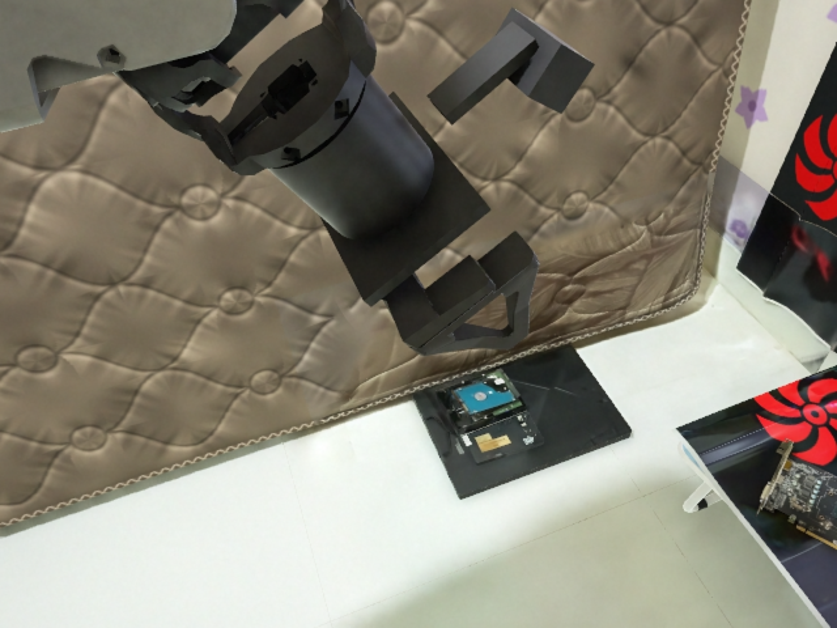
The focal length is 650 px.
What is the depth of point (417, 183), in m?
0.279
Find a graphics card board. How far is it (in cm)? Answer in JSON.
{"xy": [798, 501], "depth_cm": 92.2}
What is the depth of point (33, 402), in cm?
107.2
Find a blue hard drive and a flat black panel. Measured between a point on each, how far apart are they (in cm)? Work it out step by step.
Blue hard drive: pixel (475, 398), depth ≈ 130.5 cm
Flat black panel: pixel (566, 398), depth ≈ 133.7 cm
Offset across the image ≈ 19.0 cm
Depth offset = 133.7 − 130.5 = 3.2 cm
Total distance = √(offset across the image² + depth offset²) = √(19.0² + 3.2²) = 19.3 cm
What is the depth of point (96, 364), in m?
1.074
